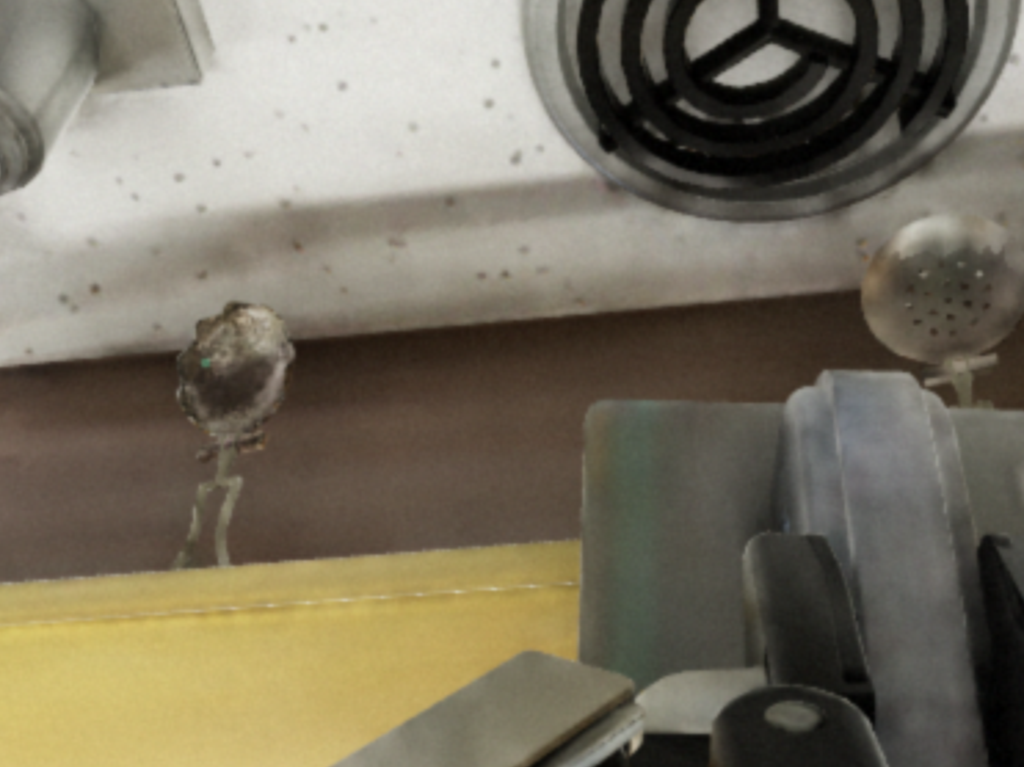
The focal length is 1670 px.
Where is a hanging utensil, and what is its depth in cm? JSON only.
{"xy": [986, 238], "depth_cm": 43.7}
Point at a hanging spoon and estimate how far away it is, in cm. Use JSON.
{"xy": [235, 365], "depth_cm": 46.7}
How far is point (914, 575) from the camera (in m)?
0.160
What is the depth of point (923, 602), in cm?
15.7
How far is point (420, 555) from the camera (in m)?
0.266
